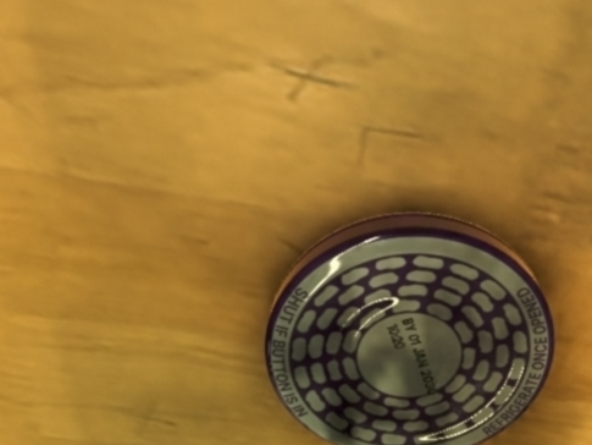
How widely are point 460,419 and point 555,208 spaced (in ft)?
0.181

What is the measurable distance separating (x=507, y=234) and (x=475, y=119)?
0.086 ft

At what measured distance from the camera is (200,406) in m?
0.135

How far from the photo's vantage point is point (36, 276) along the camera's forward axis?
124 mm

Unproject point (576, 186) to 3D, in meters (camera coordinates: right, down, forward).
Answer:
(0.058, -0.007, 0.097)

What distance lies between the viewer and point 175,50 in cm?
9.9

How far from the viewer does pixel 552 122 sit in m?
0.093

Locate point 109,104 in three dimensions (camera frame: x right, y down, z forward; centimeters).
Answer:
(-3.4, -2.2, 10.5)

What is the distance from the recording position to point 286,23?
0.309 ft

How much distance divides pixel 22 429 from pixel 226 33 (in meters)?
0.118

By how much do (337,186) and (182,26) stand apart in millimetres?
40

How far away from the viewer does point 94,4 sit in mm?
98

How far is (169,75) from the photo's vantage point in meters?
0.101

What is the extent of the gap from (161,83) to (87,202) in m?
0.031

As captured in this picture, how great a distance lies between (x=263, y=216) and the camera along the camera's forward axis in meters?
0.110

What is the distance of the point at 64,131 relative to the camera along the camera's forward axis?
109 millimetres

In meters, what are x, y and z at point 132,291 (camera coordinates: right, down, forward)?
(-0.036, 0.016, 0.123)
